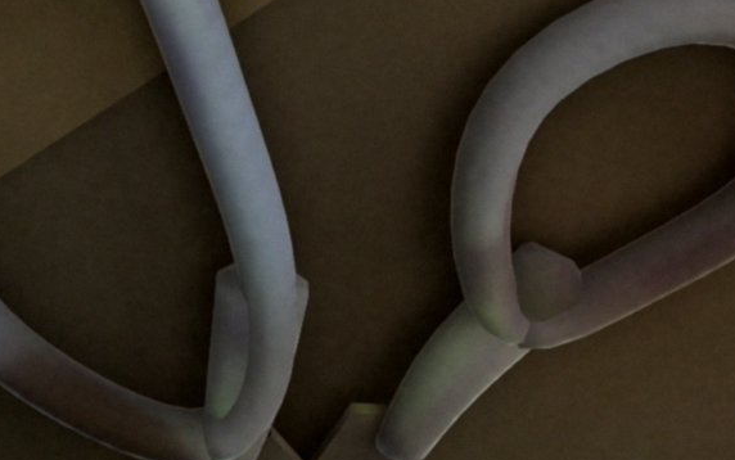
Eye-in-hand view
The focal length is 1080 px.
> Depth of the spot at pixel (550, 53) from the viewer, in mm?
101 mm
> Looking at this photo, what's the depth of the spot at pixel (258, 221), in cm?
10.9 cm
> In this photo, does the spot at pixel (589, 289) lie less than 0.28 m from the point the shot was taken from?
Yes
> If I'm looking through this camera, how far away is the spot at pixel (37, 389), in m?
0.122 m
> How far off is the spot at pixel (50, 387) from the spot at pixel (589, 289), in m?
0.062 m
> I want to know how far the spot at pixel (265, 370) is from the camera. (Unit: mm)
122 mm
